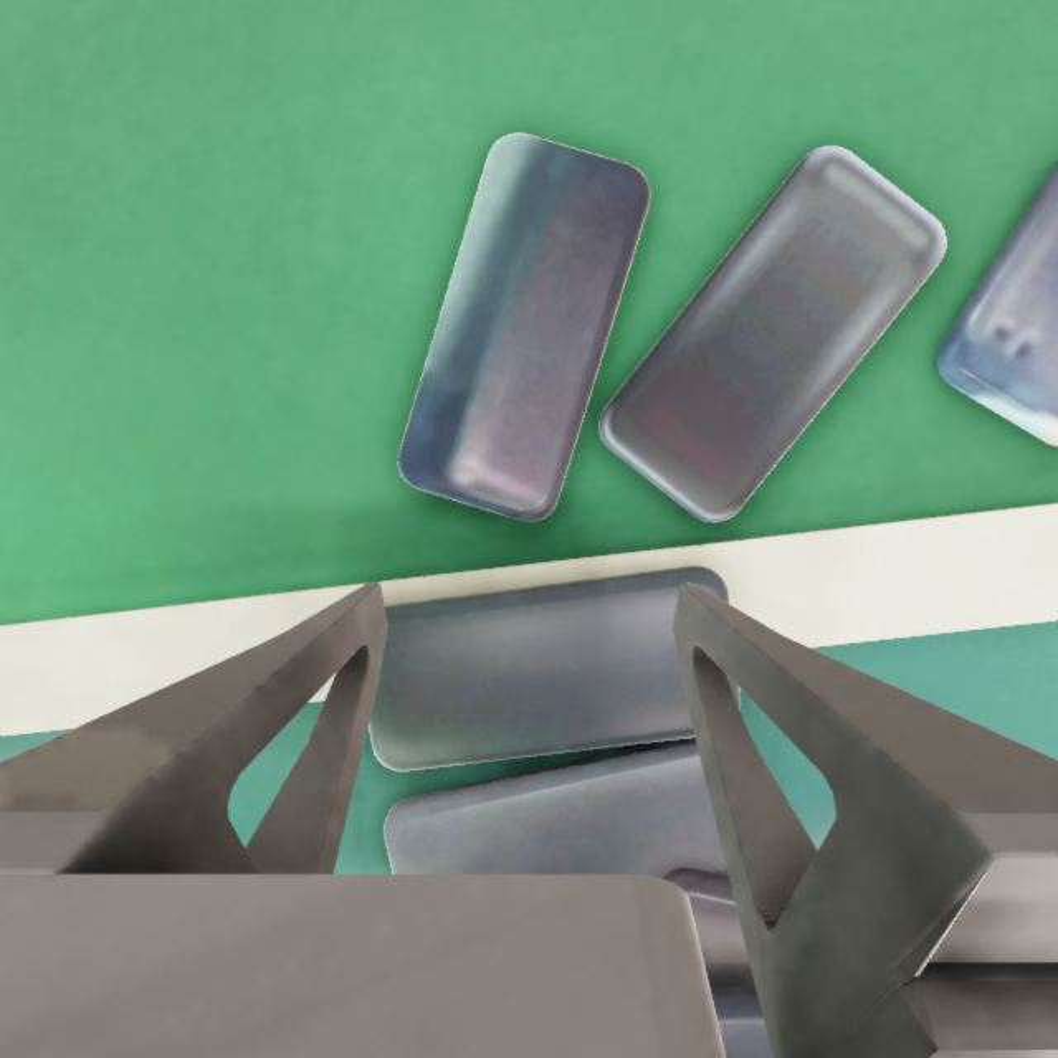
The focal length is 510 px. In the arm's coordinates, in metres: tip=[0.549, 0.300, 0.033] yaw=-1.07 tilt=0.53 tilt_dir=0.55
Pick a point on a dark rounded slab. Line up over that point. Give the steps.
Dark rounded slab: at (501, 417)
Spot straight below the gripper: (534, 581)
Offset right in the image ≈ -0.010 m
Offset up in the image ≈ 0.052 m
Image right, in the arm's axes = (cos(yaw), sin(yaw)) = (cos(-1.07), sin(-1.07)) = (0.480, -0.877)
Image up, in the arm's axes = (-sin(yaw), cos(yaw)) = (0.877, 0.480)
Move = offset right · image right + offset up · image up = -0.010 · (0.480, -0.877) + 0.052 · (0.877, 0.480) = (0.041, 0.034) m
New position = tip + move = (0.549, 0.300) + (0.041, 0.034) = (0.590, 0.334) m
Distance to move = √(0.041² + 0.034²) = 0.053 m
Lined up before moving (within 0.02 m)? 0.053 ≥ 0.02, so no
